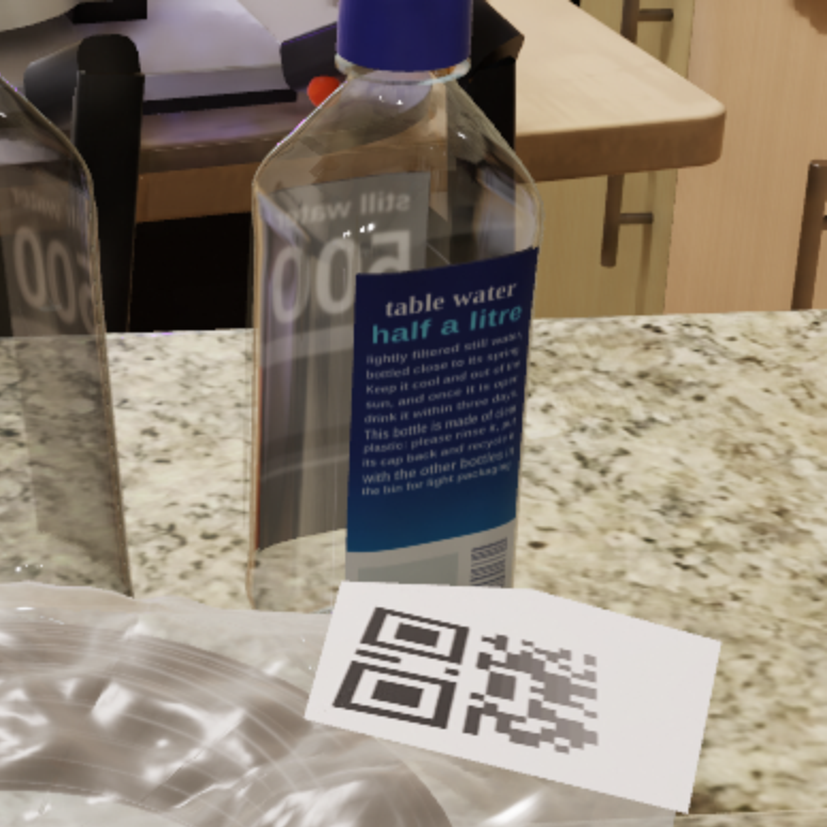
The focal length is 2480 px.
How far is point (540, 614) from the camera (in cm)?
37.4
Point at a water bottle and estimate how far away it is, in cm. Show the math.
Location: (346, 444)
Edge pixels: (245, 329), (532, 341)
Apparent size = sqrt((532 - 245)^2 + (341 - 329)^2) = 287 px
Real size ≈ 7.2 cm
Depth = focal length * real size / apparent size = 2480 * 7.2 / 287 = 62.2 cm
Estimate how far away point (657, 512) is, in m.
0.721
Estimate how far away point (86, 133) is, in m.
0.943
